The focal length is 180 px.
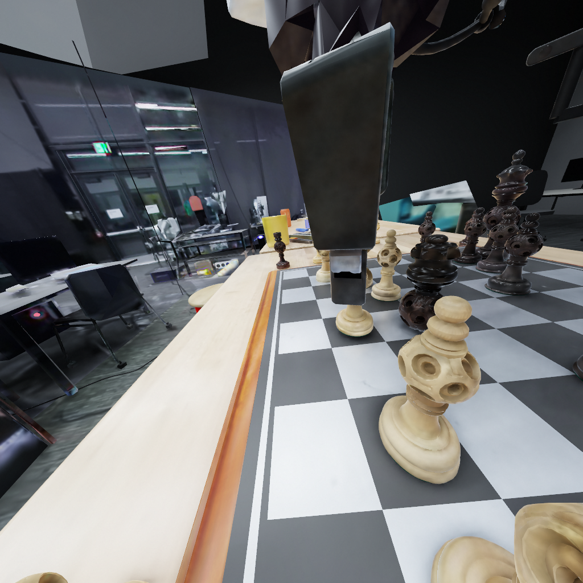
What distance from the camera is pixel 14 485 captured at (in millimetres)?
930

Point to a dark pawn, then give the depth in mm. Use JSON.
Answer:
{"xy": [475, 232], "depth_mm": 228}

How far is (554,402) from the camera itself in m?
0.083

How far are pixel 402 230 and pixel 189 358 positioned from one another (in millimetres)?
708

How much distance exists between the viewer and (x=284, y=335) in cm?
15.4

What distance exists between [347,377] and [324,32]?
0.147 meters

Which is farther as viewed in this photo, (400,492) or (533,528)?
(400,492)

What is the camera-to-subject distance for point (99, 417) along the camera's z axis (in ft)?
4.019

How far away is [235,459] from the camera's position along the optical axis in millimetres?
80

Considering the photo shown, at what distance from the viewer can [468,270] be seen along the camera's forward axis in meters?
0.223

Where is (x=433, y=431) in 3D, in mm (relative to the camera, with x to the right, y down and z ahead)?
(52, 51, 66)

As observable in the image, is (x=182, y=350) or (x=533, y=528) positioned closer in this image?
(x=533, y=528)

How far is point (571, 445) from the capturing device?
7.0cm

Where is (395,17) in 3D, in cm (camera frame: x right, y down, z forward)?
(4.0, -10.5, 6.9)

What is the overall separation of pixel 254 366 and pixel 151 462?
0.072 meters

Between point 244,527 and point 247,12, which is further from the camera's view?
point 247,12

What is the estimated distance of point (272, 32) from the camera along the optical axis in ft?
0.248

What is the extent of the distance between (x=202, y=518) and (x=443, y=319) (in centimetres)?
11.0
